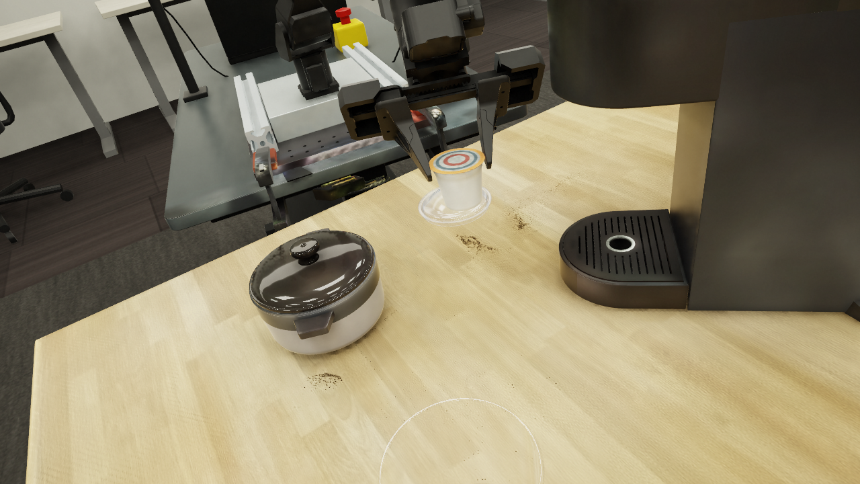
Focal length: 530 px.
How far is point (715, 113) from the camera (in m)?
0.358
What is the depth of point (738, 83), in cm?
34.4
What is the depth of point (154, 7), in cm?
112.7
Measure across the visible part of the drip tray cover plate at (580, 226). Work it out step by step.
Actual size ≈ 10.0 cm
Opposite edges: (563, 246), (674, 246)
Size in the image = 674 − 563 = 111 px
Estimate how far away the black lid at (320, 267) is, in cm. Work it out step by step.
Actual size ≈ 11.9 cm
Opposite edges: (249, 292), (373, 250)
Size in the image = √((373 − 249)² + (292 − 250)²) = 131 px
Distance from the camera = focal length × actual size ÷ size in the image = 530 × 11.9 ÷ 131 = 48.1 cm
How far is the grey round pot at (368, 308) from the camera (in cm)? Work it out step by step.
Actual size ≈ 11.2 cm
Opposite edges: (268, 329), (382, 287)
Size in the image = √((382 − 268)² + (329 − 287)²) = 121 px
Distance from the camera = focal length × actual size ÷ size in the image = 530 × 11.2 ÷ 121 = 49.1 cm
